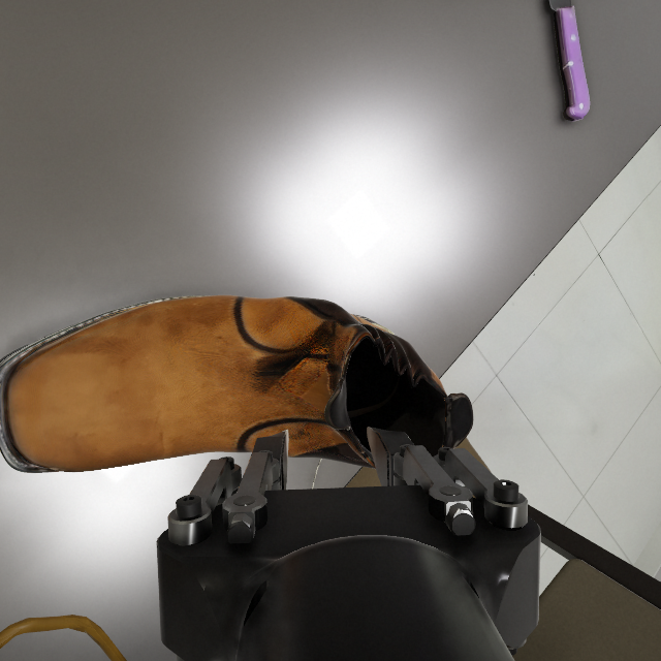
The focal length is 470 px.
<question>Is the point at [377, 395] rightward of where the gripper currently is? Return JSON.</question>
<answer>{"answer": true}</answer>
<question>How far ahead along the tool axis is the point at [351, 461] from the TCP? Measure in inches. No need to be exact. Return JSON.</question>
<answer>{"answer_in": 3}</answer>
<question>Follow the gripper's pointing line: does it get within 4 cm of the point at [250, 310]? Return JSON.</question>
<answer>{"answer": false}</answer>
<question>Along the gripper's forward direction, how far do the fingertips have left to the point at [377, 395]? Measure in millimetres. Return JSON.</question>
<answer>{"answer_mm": 134}</answer>
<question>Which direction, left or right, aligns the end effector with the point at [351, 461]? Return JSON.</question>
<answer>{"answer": "right"}</answer>
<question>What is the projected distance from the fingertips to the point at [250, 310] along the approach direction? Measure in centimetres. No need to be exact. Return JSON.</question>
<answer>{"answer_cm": 9}</answer>
